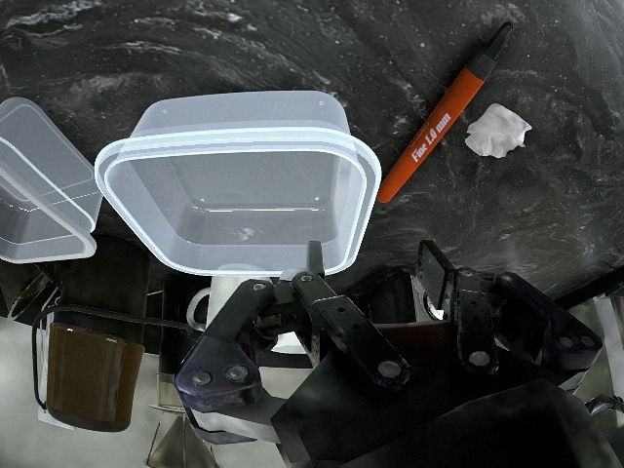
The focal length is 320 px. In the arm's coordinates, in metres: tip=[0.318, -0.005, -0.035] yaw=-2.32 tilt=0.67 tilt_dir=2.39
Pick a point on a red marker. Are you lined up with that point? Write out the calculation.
Red marker: pixel (442, 120)
Going straight down, the gripper lands at: (365, 226)
Error right in the picture ≈ 0.045 m
Error up in the picture ≈ 0.043 m
Picture right, in the arm's axes = (cos(yaw), sin(yaw)) = (cos(-2.32), sin(-2.32)) = (-0.681, -0.732)
Picture up, in the arm's axes = (-sin(yaw), cos(yaw)) = (0.732, -0.681)
Move = error right × picture right + error up × picture up = 0.045 × (-0.681, -0.732) + 0.043 × (0.732, -0.681) = (0.001, -0.062) m
New position = tip + move = (0.318, -0.005) + (0.001, -0.062) = (0.319, -0.067) m
Length of the move = √(0.001² + (-0.062)²) = 0.062 m
Lined up (within 0.02 m)? 0.062 ≥ 0.02, so no
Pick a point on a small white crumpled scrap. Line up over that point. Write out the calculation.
Small white crumpled scrap: pixel (503, 136)
Going straight down, the gripper lands at: (365, 226)
Error right in the picture ≈ 0.095 m
Error up in the picture ≈ 0.034 m
Picture right, in the arm's axes = (cos(yaw), sin(yaw)) = (cos(-2.32), sin(-2.32)) = (-0.681, -0.732)
Picture up, in the arm's axes = (-sin(yaw), cos(yaw)) = (0.732, -0.681)
Move = error right × picture right + error up × picture up = 0.095 × (-0.681, -0.732) + 0.034 × (0.732, -0.681) = (-0.040, -0.093) m
New position = tip + move = (0.318, -0.005) + (-0.040, -0.093) = (0.278, -0.098) m
Length of the move = √((-0.040)² + (-0.093)²) = 0.101 m
Lined up before moving (within 0.02 m)? 0.101 ≥ 0.02, so no
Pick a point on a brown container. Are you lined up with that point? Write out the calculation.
Brown container: pixel (83, 367)
Going straight down, the gripper lands at: (365, 226)
Error right in the picture ≈ -0.246 m
Error up in the picture ≈ -0.101 m
Picture right, in the arm's axes = (cos(yaw), sin(yaw)) = (cos(-2.32), sin(-2.32)) = (-0.681, -0.732)
Picture up, in the arm's axes = (-sin(yaw), cos(yaw)) = (0.732, -0.681)
Move = error right × picture right + error up × picture up = -0.246 × (-0.681, -0.732) + (-0.101) × (0.732, -0.681) = (0.094, 0.249) m
New position = tip + move = (0.318, -0.005) + (0.094, 0.249) = (0.412, 0.244) m
Length of the move = √(0.094² + 0.249²) = 0.266 m
Lined up (within 0.02 m)? 0.266 ≥ 0.02, so no
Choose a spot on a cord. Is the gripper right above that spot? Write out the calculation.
Cord: pixel (87, 310)
Going straight down, the gripper lands at: (365, 226)
Error right in the picture ≈ -0.244 m
Error up in the picture ≈ -0.090 m
Picture right, in the arm's axes = (cos(yaw), sin(yaw)) = (cos(-2.32), sin(-2.32)) = (-0.681, -0.732)
Picture up, in the arm's axes = (-sin(yaw), cos(yaw)) = (0.732, -0.681)
Move = error right × picture right + error up × picture up = -0.244 × (-0.681, -0.732) + (-0.090) × (0.732, -0.681) = (0.100, 0.240) m
New position = tip + move = (0.318, -0.005) + (0.100, 0.240) = (0.418, 0.235) m
Length of the move = √(0.100² + 0.240²) = 0.260 m
Lined up (within 0.02 m)? 0.260 ≥ 0.02, so no
